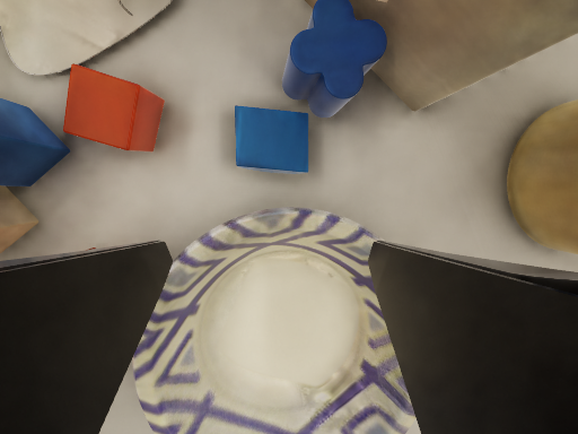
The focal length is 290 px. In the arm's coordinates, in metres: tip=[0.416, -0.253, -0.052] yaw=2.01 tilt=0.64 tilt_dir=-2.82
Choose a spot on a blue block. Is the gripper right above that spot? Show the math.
Blue block: at (262, 137)
Going straight down, the gripper lands at: (268, 235)
Error right in the image ≈ -0.003 m
Error up in the image ≈ 0.049 m
Image right, in the arm's axes = (cos(yaw), sin(yaw)) = (cos(2.01), sin(2.01)) = (-0.425, 0.905)
Image up, in the arm's axes = (-sin(yaw), cos(yaw)) = (-0.905, -0.425)
Move = error right × image right + error up × image up = -0.003 × (-0.425, 0.905) + 0.049 × (-0.905, -0.425) = (-0.043, -0.024) m
New position = tip + move = (0.416, -0.253) + (-0.043, -0.024) = (0.373, -0.277) m
Length of the move = √((-0.043)² + (-0.024)²) = 0.049 m
Lined up (within 0.02 m)? 0.049 ≥ 0.02, so no
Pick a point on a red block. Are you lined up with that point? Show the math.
Red block: at (95, 96)
Going straight down, the gripper lands at: (268, 235)
Error right in the image ≈ -0.074 m
Error up in the image ≈ 0.063 m
Image right, in the arm's axes = (cos(yaw), sin(yaw)) = (cos(2.01), sin(2.01)) = (-0.425, 0.905)
Image up, in the arm's axes = (-sin(yaw), cos(yaw)) = (-0.905, -0.425)
Move = error right × image right + error up × image up = -0.074 × (-0.425, 0.905) + 0.063 × (-0.905, -0.425) = (-0.026, -0.094) m
New position = tip + move = (0.416, -0.253) + (-0.026, -0.094) = (0.390, -0.347) m
Length of the move = √((-0.026)² + (-0.094)²) = 0.098 m
Lined up (within 0.02 m)? 0.098 ≥ 0.02, so no
